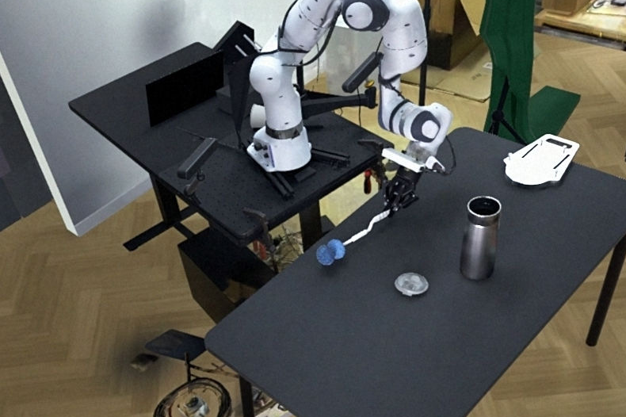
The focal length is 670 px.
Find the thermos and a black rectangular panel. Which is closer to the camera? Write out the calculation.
Thermos: at (471, 258), depth ~ 182.6 cm
Black rectangular panel: at (182, 82), depth ~ 246.6 cm
Compare the depths: 182.6 < 246.6
Closer: thermos
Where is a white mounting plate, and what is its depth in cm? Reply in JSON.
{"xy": [530, 162], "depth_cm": 216.5}
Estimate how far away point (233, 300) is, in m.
2.487
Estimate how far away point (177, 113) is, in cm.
256.1
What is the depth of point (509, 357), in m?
1.681
